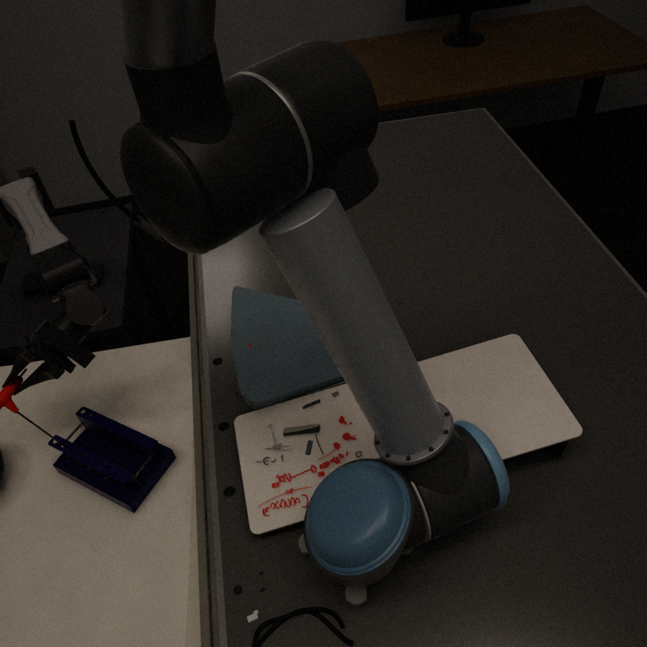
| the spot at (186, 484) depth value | 102.2cm |
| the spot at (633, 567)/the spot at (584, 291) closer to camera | the spot at (633, 567) |
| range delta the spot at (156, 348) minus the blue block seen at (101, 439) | 19.7cm |
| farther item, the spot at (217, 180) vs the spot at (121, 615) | the spot at (121, 615) |
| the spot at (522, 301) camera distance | 100.8cm |
